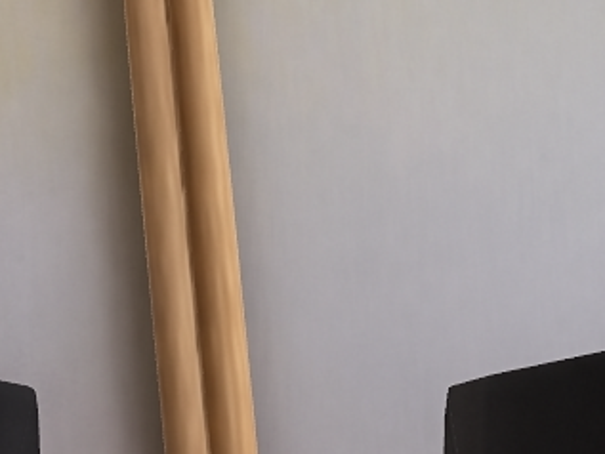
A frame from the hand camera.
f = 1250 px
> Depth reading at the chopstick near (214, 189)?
17.7 centimeters
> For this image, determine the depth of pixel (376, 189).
18.4 centimeters
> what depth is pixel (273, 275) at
18.4 centimeters
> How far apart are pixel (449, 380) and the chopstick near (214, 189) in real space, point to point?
4.5 centimeters
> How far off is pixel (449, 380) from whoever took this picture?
18.5 centimeters
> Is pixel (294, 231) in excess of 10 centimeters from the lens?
Yes
